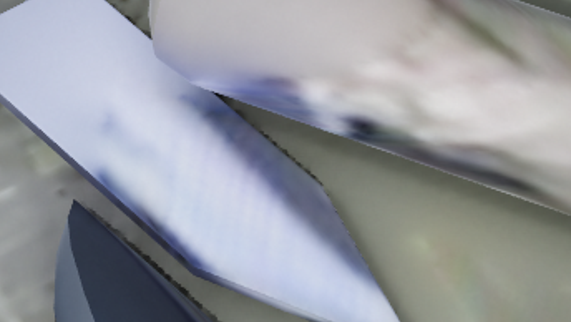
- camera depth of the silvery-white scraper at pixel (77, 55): 0.558 metres
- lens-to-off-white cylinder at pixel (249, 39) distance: 0.533 metres
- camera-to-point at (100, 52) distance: 0.559 metres
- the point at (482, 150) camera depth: 0.529 metres
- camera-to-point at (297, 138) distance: 0.556 metres
